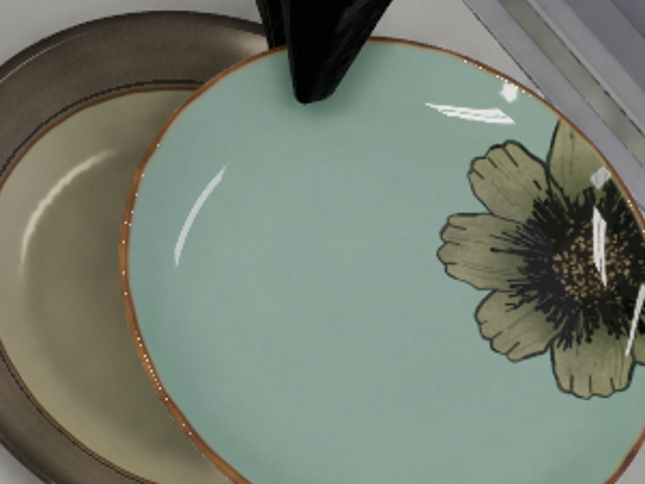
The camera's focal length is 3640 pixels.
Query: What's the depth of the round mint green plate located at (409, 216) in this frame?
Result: 1.29 m
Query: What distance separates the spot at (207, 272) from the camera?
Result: 1.25 m
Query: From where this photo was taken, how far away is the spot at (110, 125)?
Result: 1.37 m
